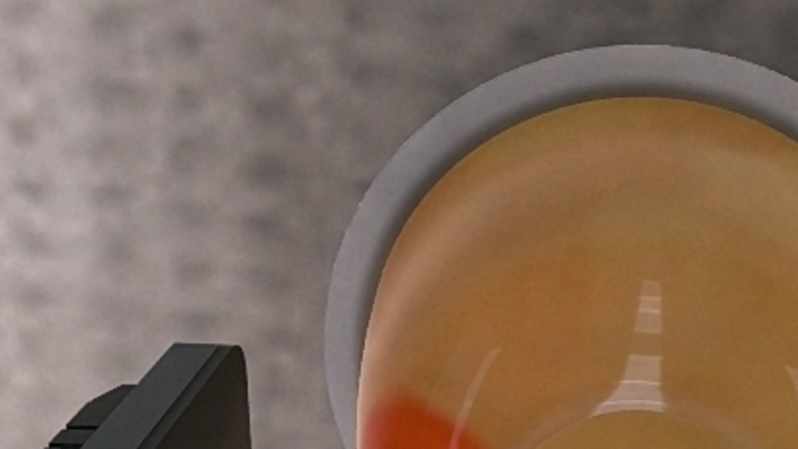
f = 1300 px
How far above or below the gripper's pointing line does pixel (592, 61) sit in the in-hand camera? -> 1.4 inches up.
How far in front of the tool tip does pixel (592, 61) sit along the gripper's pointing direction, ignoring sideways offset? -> 1.2 inches.
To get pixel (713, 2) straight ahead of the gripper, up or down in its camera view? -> Up.
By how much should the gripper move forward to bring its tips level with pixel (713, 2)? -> 1.2 inches.
